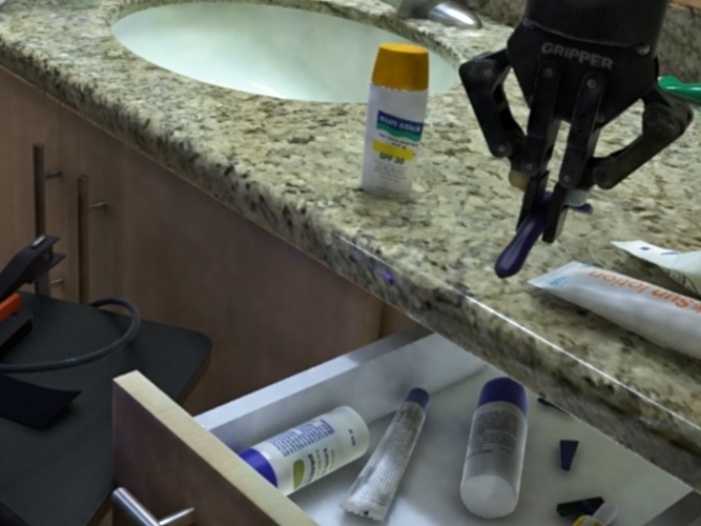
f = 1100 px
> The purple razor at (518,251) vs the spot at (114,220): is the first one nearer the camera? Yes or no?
yes
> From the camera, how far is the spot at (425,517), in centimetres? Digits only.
71.7
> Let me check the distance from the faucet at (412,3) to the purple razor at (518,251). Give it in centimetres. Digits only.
75.0
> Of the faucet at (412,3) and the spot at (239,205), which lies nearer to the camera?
spot at (239,205)
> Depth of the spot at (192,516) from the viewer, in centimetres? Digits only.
62.7
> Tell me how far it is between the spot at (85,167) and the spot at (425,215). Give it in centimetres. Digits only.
42.0
